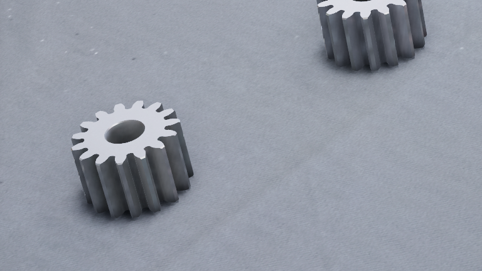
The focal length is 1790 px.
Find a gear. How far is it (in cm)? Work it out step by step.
Position in the image: (113, 159)
Opposite edges: (78, 173), (186, 145)
Span in the image = √((186 - 78)² + (173 - 145)²) = 112 px
True span ≈ 4.2 cm
Depth = focal length · true span / span in the image = 1790 · 4.2 / 112 = 67.1 cm
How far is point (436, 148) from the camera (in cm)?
67.1
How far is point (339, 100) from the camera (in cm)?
71.2
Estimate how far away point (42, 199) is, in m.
0.696
